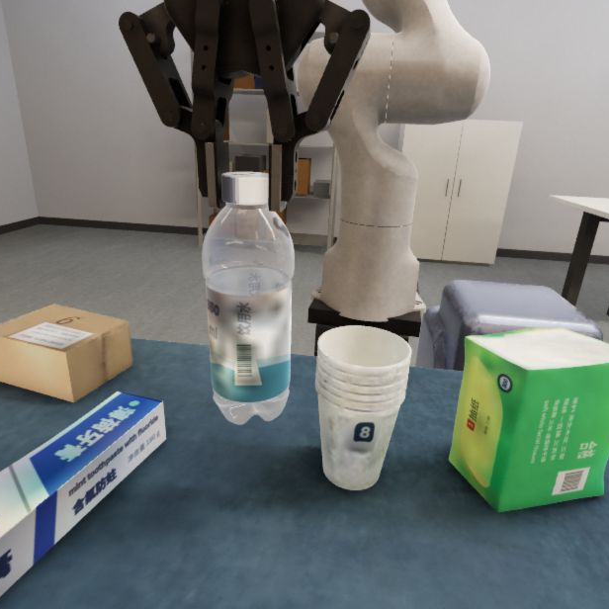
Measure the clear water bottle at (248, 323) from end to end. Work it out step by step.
Physical span ≈ 13.9 cm
Endpoints: (248, 205), (248, 420)
Span in the image = 420 − 205 = 215 px
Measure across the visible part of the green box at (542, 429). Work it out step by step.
Physical span ≈ 14.7 cm
Endpoints: (532, 507), (556, 327)
Span in the image = √((556 − 532)² + (507 − 327)²) = 182 px
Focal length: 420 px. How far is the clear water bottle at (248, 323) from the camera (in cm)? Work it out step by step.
Distance = focal length × physical span / span in the image = 420 × 13.9 / 215 = 27.2 cm
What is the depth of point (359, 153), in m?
0.576
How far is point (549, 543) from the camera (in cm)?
31.2
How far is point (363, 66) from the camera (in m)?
0.537
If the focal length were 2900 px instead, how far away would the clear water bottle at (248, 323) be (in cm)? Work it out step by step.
Distance = focal length × physical span / span in the image = 2900 × 13.9 / 215 = 187.5 cm
